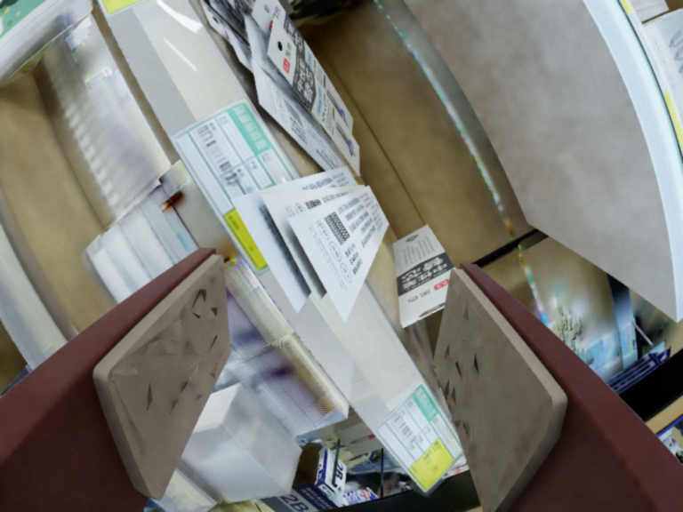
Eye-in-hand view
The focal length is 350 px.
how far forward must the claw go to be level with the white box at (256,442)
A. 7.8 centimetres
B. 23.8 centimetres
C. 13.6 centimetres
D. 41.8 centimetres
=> C
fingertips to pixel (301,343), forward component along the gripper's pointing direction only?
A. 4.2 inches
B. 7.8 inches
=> B
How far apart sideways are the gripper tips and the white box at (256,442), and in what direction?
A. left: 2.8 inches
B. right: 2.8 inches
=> A
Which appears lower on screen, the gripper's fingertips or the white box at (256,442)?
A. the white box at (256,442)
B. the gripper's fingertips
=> A
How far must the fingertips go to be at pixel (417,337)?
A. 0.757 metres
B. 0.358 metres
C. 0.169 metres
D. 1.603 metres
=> C
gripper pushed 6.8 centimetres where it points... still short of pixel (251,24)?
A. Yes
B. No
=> A
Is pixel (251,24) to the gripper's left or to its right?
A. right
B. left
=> B
